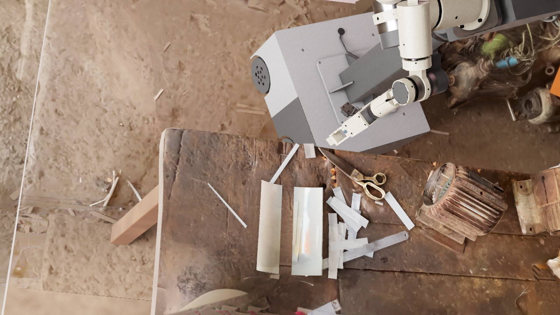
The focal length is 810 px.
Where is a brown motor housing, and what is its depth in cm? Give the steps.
Location: (448, 195)
Edge pixels: (424, 188), (499, 222)
Size in pixels = √((499 - 424)² + (222 - 188)²) = 82 px
True size ≈ 21.9 cm
Depth = focal length × true size / size in pixels = 810 × 21.9 / 82 = 216.3 cm
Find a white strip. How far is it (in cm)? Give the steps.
Location: (364, 224)
Edge pixels: (332, 199), (367, 224)
Size in pixels = √((367 - 332)² + (224 - 199)²) = 43 px
True size ≈ 11.7 cm
Depth = focal length × true size / size in pixels = 810 × 11.7 / 43 = 220.4 cm
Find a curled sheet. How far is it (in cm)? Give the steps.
Location: (303, 218)
Edge pixels: (306, 275), (308, 187)
Size in pixels = √((308 - 306)² + (275 - 187)²) = 88 px
True size ≈ 22.8 cm
Depth = focal length × true size / size in pixels = 810 × 22.8 / 88 = 209.9 cm
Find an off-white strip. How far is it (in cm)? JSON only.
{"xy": [345, 245], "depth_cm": 210.8}
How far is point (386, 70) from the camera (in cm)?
270.0
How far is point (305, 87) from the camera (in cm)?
289.3
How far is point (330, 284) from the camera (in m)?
2.065
